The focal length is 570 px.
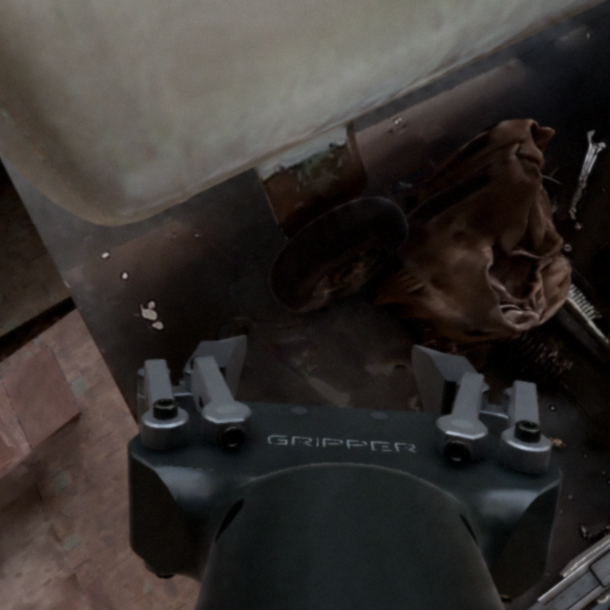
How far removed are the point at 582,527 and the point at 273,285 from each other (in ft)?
0.921

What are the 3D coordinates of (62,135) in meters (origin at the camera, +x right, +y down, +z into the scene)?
(-0.091, -0.064, 0.212)

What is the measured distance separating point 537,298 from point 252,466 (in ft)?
1.074

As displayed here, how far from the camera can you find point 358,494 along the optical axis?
0.283ft

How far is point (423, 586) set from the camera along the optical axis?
0.070 m

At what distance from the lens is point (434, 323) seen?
424 mm

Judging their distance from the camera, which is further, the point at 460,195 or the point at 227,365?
the point at 460,195

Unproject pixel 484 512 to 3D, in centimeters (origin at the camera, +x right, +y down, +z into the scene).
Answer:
(3.4, 3.9, 10.8)

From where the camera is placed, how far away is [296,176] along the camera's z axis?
37.2 centimetres

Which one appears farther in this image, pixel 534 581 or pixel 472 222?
pixel 472 222

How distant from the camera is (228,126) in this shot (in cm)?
25.1

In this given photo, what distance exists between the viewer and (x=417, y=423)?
5.51 inches

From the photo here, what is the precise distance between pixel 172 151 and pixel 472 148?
22.2 cm

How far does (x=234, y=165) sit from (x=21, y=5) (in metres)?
0.127

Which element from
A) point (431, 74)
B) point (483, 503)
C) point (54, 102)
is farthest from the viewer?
point (431, 74)

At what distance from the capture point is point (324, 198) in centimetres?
38.7

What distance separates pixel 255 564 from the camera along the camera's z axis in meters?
0.077
